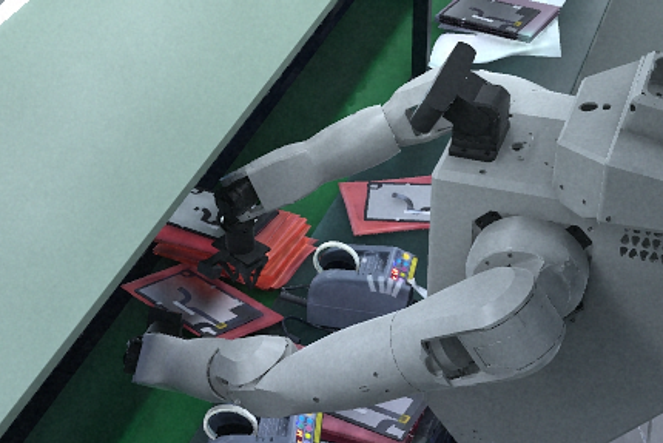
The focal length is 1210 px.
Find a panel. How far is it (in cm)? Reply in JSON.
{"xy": [509, 22], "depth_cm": 328.9}
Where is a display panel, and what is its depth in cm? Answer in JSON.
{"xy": [201, 300], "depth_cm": 247.4}
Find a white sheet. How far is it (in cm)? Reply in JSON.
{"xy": [478, 42], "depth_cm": 327.3}
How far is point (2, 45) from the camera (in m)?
2.415
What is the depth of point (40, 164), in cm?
205.0
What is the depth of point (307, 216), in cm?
272.4
